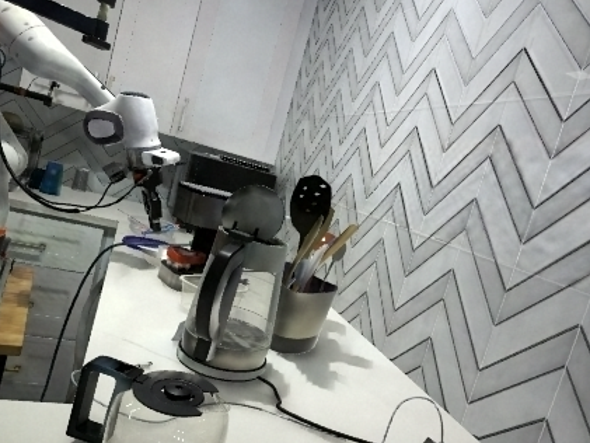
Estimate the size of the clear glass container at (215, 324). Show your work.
Real span ≈ 29.7 cm
Edges: (216, 367), (274, 192)
Apparent span = √((274 - 216)² + (367 - 192)²) = 184 px
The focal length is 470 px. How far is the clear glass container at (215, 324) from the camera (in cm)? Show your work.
Depth = focal length · real span / apparent span = 470 · 29.7 / 184 = 75.9 cm
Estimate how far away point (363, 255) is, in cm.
129.5
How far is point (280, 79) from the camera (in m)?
2.212
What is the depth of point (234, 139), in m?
2.200
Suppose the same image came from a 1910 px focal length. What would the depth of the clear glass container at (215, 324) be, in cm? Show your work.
Depth = focal length · real span / apparent span = 1910 · 29.7 / 184 = 308.3 cm
